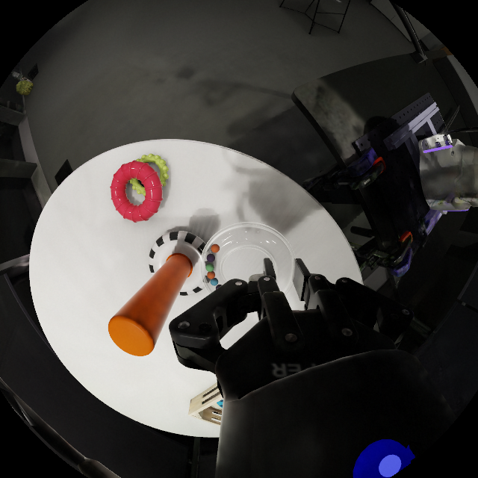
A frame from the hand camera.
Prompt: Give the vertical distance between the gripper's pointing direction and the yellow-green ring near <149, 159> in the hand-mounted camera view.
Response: 11.5 centimetres up.

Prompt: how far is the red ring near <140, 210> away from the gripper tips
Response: Approximately 21.3 centimetres.

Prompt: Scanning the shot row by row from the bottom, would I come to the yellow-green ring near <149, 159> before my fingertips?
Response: No.

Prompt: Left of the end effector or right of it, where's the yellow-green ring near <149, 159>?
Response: Left.

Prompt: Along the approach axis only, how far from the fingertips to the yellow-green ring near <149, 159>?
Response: Approximately 12.3 centimetres.

